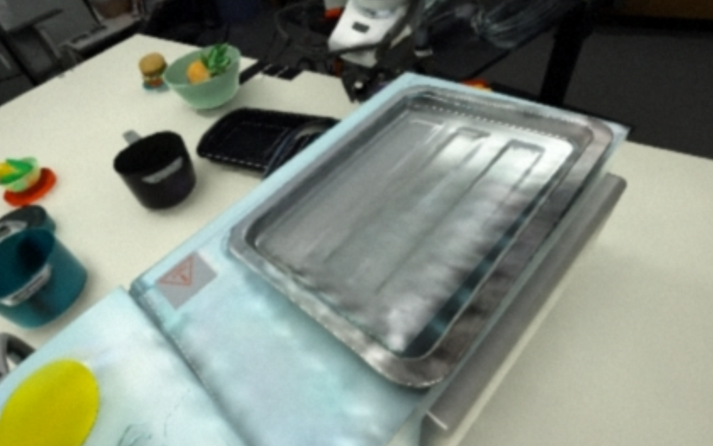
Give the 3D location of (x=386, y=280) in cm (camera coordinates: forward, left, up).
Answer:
(22.9, -1.4, -3.2)

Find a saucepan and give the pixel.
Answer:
(165, 155)

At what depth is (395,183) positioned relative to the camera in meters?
0.284

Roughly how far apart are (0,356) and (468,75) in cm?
72.8

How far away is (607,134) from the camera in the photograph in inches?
10.90

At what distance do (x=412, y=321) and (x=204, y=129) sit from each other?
0.650m

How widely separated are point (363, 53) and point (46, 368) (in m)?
0.417

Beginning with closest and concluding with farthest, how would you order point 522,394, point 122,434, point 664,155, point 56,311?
point 122,434 < point 522,394 < point 56,311 < point 664,155

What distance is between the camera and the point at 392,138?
0.323m

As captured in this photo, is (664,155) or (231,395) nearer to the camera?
(231,395)

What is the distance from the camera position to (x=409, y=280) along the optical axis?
0.227 metres

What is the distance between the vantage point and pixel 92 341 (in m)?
0.204

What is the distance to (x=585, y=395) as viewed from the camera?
38.3cm

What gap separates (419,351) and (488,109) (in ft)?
0.680

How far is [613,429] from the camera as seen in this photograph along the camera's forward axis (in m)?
0.367

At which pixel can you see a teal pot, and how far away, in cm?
(43,282), 39.0 cm

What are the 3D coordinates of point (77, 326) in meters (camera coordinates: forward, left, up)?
(0.211, 0.175, -0.064)

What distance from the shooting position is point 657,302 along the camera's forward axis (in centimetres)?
43.8

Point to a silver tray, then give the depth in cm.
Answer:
[342, 262], 24.1 cm

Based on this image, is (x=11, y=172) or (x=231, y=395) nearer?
(x=231, y=395)
